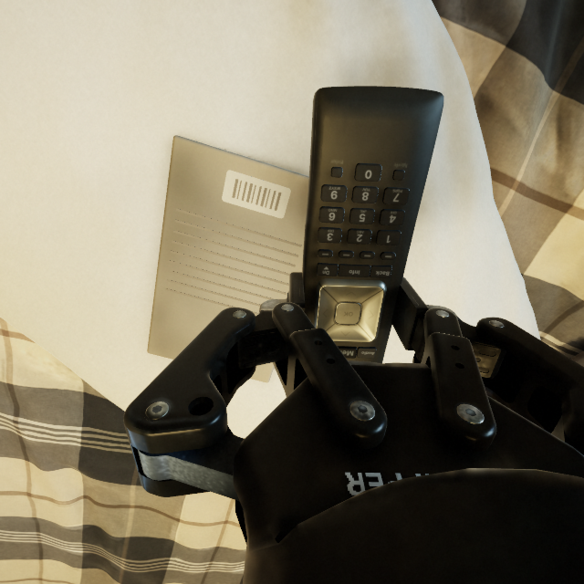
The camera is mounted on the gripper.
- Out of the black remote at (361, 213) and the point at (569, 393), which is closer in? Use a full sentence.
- Weighing the black remote at (361, 213) against the point at (569, 393) for camera distance, the nearer is the point at (569, 393).
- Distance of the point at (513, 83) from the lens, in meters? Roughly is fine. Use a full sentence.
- The distance from the camera to the point at (513, 83) is 0.23 meters.
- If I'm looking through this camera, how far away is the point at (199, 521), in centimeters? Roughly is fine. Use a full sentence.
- From where the picture was taken, the point at (199, 521) is about 52 centimeters away.
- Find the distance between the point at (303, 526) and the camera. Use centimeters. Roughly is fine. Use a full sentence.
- The point at (303, 526) appears at a camera distance of 5 centimeters.
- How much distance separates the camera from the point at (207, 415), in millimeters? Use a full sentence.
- The depth of the point at (207, 415) is 76 millimeters.
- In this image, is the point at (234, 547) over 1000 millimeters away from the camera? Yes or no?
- no
